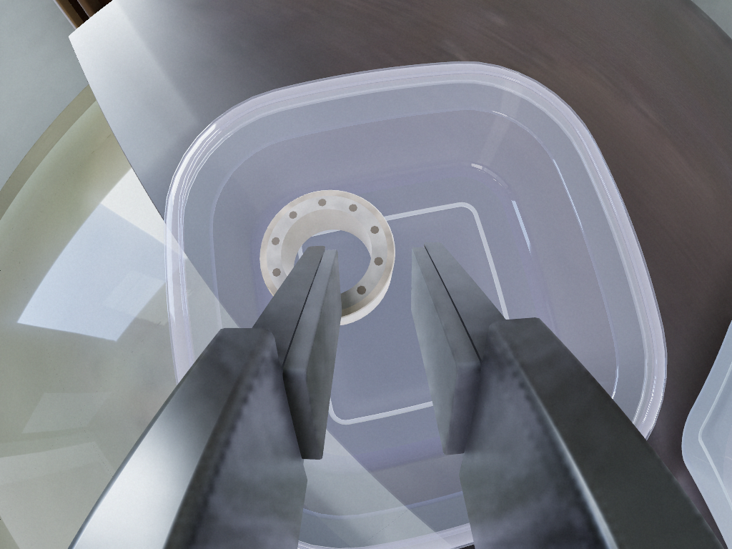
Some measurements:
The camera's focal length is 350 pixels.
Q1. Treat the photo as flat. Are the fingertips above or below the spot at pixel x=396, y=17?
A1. Below

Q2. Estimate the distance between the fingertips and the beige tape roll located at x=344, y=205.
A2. Approximately 3.0 cm

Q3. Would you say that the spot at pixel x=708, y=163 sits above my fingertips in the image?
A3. Yes

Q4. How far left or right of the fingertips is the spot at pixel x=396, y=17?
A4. Right by 1.4 cm

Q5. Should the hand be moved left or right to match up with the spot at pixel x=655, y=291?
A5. Right

